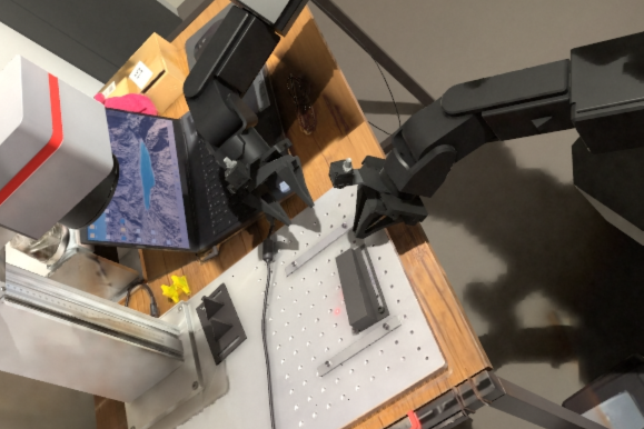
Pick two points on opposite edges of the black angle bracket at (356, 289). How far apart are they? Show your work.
True span ≈ 5.2 cm
Opposite edges: (342, 294), (378, 282)
Span in the image = √((378 − 342)² + (294 − 282)²) = 38 px
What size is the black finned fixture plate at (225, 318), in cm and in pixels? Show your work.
True span ≈ 9.8 cm
Opposite edges: (209, 295), (231, 352)
Span in the image = √((231 − 209)² + (352 − 295)²) = 61 px
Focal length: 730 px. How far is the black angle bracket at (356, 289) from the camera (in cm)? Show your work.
Depth = focal length × true span ÷ span in the image = 730 × 5.2 ÷ 38 = 99.9 cm
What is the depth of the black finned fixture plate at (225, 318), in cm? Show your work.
Depth = focal length × true span ÷ span in the image = 730 × 9.8 ÷ 61 = 117.3 cm
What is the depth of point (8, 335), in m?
1.02
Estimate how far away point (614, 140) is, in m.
0.80
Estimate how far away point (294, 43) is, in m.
1.35
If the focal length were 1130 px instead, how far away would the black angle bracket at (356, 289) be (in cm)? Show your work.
Depth = focal length × true span ÷ span in the image = 1130 × 5.2 ÷ 38 = 154.6 cm
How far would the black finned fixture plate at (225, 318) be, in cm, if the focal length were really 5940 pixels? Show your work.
Depth = focal length × true span ÷ span in the image = 5940 × 9.8 ÷ 61 = 954.3 cm
